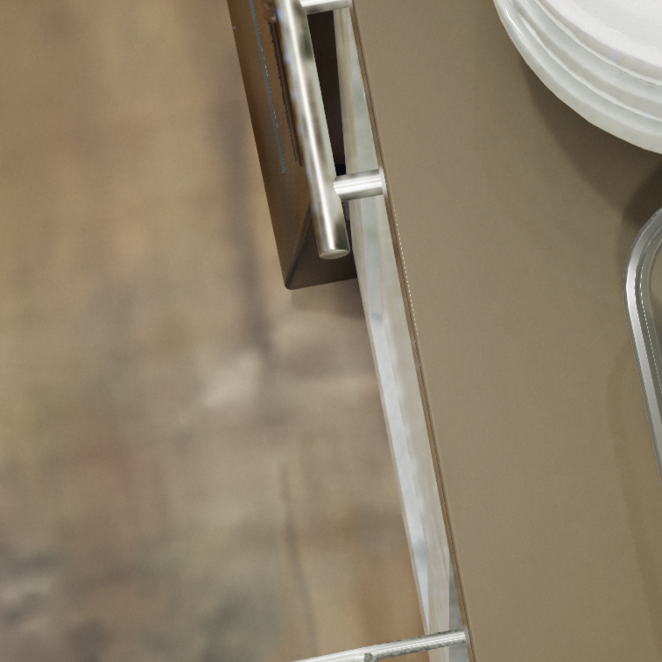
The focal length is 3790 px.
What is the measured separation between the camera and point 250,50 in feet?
7.18

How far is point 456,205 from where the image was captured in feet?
4.23

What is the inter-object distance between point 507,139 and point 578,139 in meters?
0.02

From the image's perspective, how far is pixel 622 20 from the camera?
121.9 centimetres

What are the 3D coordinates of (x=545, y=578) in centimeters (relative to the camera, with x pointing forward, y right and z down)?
(125.3, 7.1, 8.2)

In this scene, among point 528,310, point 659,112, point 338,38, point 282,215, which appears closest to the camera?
point 659,112

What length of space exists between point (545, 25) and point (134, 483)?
104.1 cm

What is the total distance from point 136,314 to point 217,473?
0.354 feet

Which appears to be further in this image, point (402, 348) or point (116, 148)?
point (116, 148)

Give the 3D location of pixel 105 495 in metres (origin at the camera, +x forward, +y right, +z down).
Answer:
(2.205, -0.131, 0.095)

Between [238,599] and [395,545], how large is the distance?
9.6 cm

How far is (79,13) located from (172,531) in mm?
324

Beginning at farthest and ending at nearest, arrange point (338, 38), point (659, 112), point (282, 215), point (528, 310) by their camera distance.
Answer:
point (282, 215) → point (338, 38) → point (528, 310) → point (659, 112)

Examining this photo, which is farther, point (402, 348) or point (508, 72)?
point (402, 348)

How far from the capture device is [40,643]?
85.93 inches

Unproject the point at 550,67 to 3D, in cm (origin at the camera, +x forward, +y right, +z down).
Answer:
(122.8, 7.1, -8.5)

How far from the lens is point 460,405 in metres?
1.27

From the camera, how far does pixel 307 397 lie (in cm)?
221.7

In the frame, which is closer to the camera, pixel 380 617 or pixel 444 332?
pixel 444 332

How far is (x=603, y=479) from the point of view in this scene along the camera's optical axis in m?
1.26

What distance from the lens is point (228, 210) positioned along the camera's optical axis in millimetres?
2250

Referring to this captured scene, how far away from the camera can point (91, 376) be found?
7.299 feet

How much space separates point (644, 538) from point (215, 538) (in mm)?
958
